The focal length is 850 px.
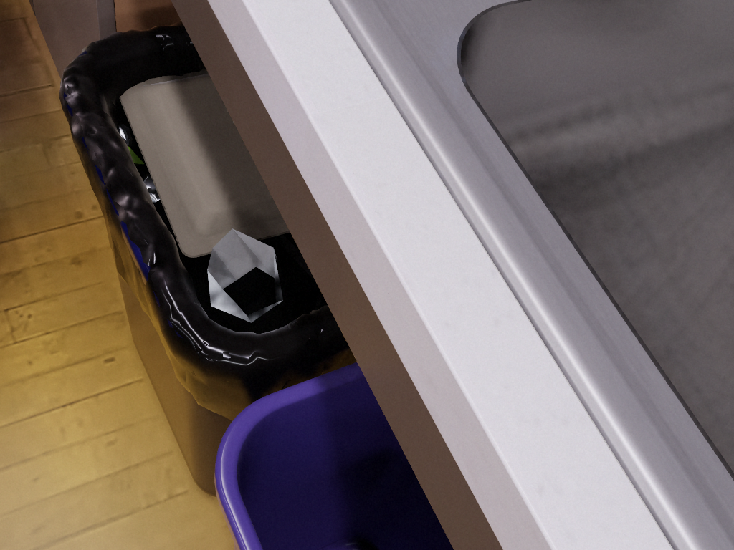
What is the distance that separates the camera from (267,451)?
2.425ft

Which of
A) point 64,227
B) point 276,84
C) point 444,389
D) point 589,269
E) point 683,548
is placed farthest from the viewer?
point 64,227

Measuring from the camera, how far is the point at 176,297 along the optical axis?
706 millimetres

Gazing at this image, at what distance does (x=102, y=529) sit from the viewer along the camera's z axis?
1.084 metres

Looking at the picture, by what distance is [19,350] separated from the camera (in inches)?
46.92

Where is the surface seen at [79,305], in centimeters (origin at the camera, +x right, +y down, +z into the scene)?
(-42.3, 4.5, 124.6)

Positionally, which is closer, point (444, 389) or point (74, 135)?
point (444, 389)

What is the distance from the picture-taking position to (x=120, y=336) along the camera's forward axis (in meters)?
1.232

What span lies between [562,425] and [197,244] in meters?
0.559

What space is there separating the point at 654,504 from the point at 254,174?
0.613 meters

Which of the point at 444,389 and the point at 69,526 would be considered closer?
the point at 444,389

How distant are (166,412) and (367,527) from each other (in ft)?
1.006

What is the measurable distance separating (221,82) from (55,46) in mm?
826

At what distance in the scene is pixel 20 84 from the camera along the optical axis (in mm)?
1447

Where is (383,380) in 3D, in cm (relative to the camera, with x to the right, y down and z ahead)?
(0.9, 5.8, 46.6)

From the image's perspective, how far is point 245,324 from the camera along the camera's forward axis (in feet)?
2.390

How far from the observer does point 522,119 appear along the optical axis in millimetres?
520

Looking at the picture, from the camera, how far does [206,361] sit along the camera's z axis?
68.8 centimetres

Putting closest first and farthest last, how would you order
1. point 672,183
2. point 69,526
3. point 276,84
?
point 276,84 < point 672,183 < point 69,526

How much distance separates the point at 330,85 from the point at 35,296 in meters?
0.996

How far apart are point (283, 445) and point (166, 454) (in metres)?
0.458

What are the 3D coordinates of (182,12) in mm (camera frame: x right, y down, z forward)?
(-133, -189, 609)

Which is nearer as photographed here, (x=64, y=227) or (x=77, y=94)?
(x=77, y=94)
